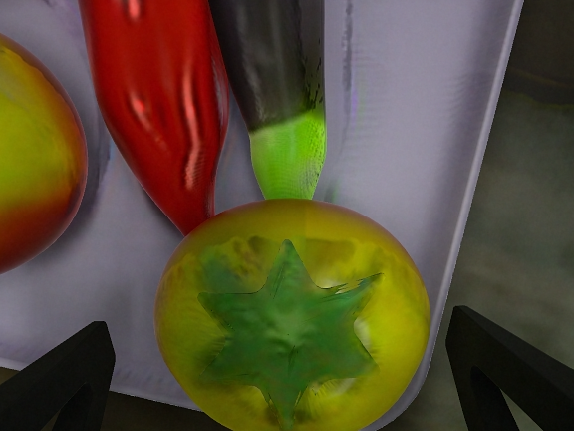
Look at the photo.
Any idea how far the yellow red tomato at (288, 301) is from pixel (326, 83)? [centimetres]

about 8.4 cm

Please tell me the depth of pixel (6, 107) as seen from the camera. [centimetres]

about 10.2 cm

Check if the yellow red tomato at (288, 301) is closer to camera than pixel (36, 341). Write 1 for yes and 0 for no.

1

